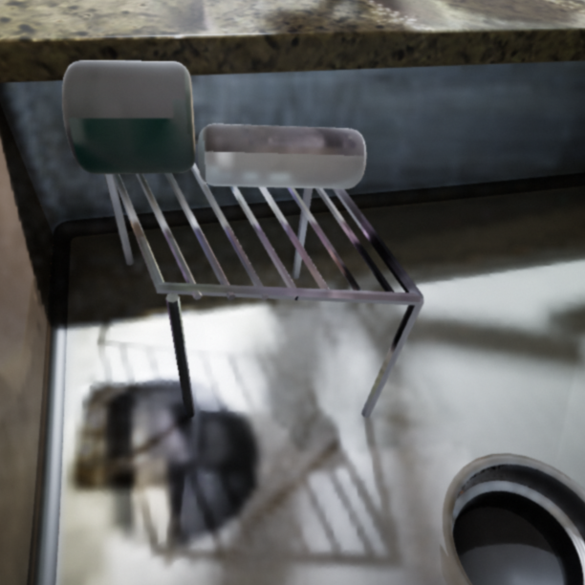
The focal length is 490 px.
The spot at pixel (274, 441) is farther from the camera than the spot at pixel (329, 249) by 2.3 inches.
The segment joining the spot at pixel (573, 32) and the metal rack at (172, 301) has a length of 13.2 inches.
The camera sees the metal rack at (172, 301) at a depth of 8.1 inches.
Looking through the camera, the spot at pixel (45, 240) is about 13.2 inches away.
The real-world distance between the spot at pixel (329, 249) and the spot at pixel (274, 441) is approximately 4.9 inches.
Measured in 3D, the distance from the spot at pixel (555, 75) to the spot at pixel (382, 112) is 5.5 inches.
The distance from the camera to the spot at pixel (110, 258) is 14.2 inches.
